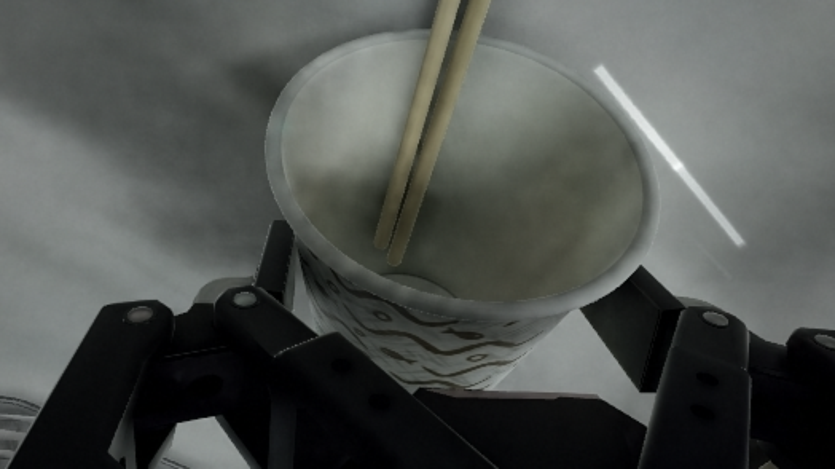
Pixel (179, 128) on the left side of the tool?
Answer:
Yes.
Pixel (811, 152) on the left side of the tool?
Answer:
No.
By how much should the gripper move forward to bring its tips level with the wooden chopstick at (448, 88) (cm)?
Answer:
Counting only the direction the gripper points, the wooden chopstick at (448, 88) is ahead of the jaw tips by 0.8 cm.
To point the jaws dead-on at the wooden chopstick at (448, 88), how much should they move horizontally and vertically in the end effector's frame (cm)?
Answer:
The sideways and vertical offset from the gripper's axis to the wooden chopstick at (448, 88) is 0.4 cm to the right and 4.5 cm up.
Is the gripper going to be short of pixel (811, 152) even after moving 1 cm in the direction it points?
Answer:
Yes.
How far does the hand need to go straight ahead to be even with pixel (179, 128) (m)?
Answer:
Along where the gripper points, the separation between its tips and pixel (179, 128) is 0.027 m.
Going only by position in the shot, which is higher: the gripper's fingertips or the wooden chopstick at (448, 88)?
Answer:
The wooden chopstick at (448, 88) is higher in the shot.
